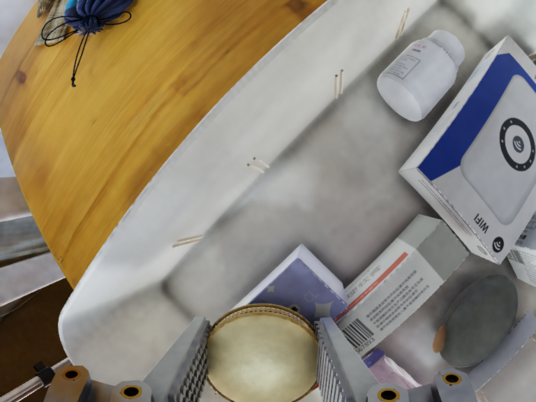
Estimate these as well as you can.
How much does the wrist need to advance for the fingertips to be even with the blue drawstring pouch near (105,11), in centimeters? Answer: 4.6 cm
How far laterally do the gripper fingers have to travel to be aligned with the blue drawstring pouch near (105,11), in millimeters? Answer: 128 mm left
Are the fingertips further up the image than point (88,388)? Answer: yes
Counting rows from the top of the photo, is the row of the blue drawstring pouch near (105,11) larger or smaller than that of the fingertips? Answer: smaller
